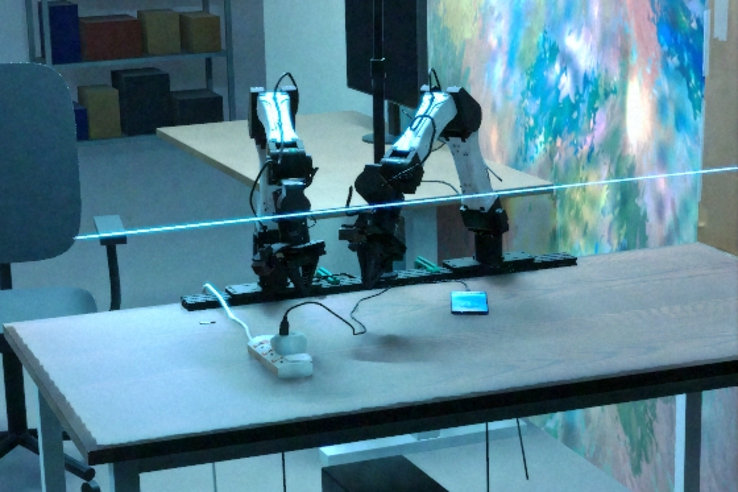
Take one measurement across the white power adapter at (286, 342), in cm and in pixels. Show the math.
Actual size ≈ 6.8 cm
Endpoints: (270, 342), (307, 342)
Apparent size = 307 − 270 = 37 px
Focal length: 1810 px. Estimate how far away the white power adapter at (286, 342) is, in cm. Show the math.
Depth = focal length × actual size ÷ apparent size = 1810 × 6.8 ÷ 37 = 332.6 cm
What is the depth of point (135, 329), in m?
3.660
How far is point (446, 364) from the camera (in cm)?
335.5
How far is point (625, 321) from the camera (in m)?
3.598
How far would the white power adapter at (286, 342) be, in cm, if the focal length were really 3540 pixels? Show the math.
Depth = focal length × actual size ÷ apparent size = 3540 × 6.8 ÷ 37 = 650.6 cm
